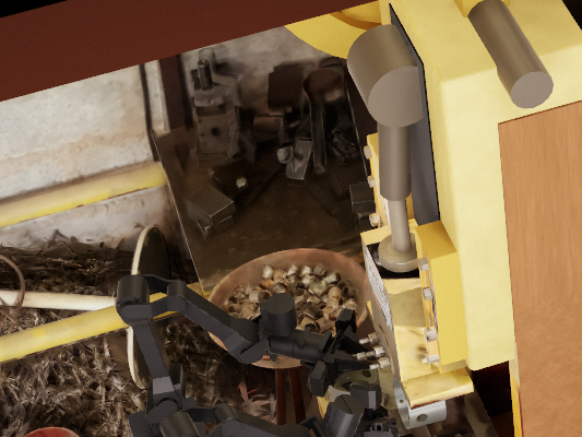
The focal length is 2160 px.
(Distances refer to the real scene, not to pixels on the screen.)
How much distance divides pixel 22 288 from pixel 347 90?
923 mm

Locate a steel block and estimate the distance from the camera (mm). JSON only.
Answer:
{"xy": [213, 203], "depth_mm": 5015}

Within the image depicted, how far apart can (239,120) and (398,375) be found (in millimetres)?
1468

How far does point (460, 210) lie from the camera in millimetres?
3581

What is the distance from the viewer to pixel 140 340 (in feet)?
13.518

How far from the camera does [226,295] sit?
4.711 meters

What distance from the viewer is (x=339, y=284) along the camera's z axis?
4690mm

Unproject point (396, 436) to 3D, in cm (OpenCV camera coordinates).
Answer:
(19.5, 40.0, 397.3)

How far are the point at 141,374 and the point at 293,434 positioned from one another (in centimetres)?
131.0

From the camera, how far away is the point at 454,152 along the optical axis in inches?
137.72

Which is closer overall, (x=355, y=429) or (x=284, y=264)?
(x=355, y=429)

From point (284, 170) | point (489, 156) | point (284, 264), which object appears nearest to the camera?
point (489, 156)

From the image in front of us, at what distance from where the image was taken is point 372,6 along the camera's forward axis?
3.908 metres

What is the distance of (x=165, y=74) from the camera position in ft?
17.109

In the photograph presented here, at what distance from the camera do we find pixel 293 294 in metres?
4.746

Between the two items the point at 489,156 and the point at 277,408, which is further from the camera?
the point at 277,408

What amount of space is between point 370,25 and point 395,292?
19.44 inches

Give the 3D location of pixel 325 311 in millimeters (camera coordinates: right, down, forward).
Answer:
(75, 199, 4611)
